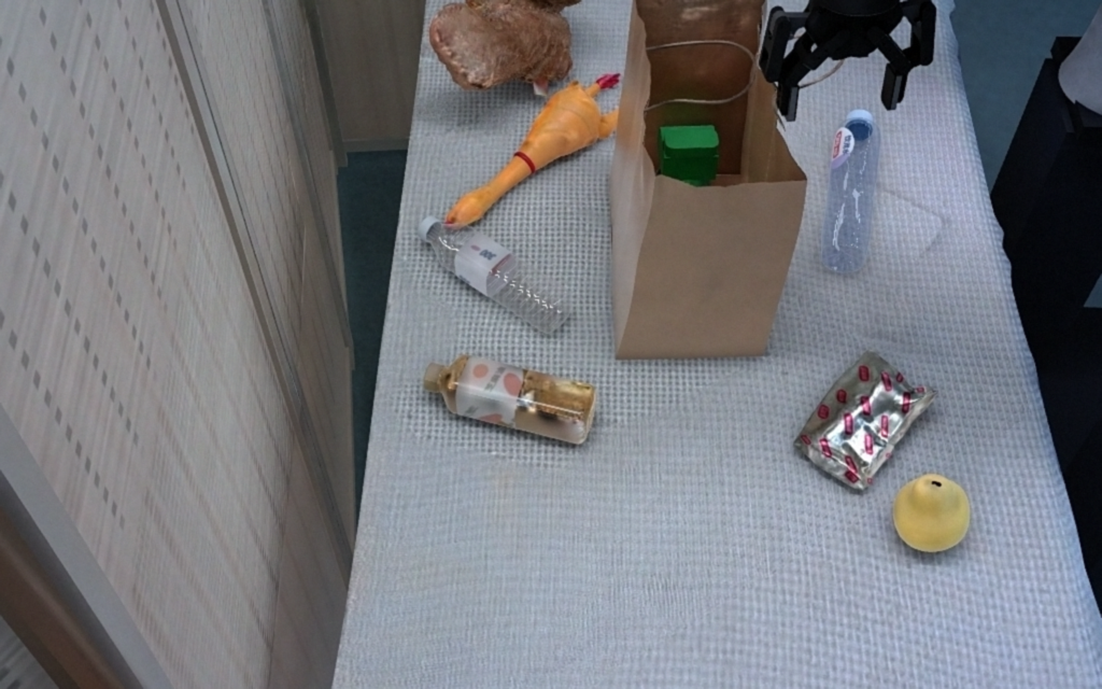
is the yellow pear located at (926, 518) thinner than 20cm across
Yep

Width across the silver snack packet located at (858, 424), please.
9cm

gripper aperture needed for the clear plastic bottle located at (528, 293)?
6cm

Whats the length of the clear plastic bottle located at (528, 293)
20cm

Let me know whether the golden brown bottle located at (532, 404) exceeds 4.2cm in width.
Yep

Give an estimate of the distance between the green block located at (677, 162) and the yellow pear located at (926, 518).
49cm

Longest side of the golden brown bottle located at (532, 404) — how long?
17cm

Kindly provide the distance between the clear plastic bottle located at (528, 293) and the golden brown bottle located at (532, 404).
15cm

